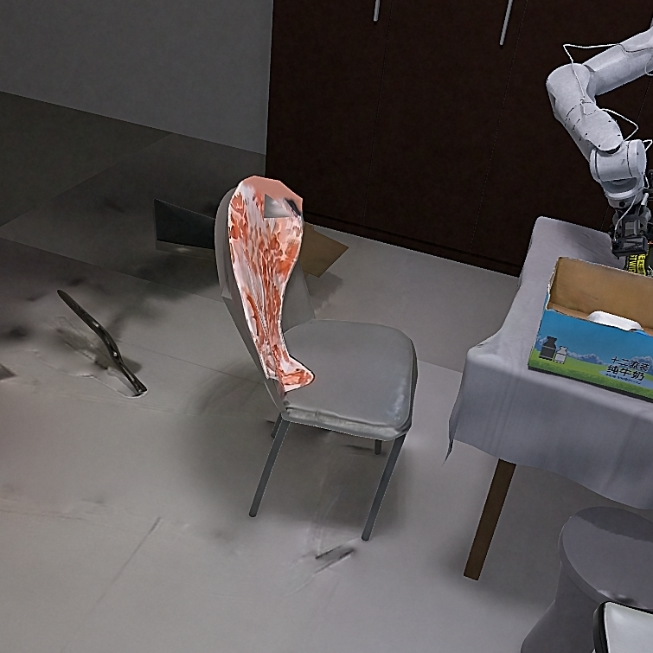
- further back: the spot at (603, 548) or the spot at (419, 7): spot at (419, 7)
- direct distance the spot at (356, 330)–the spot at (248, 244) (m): 0.47
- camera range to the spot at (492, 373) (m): 1.43
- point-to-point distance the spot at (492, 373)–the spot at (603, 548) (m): 0.43
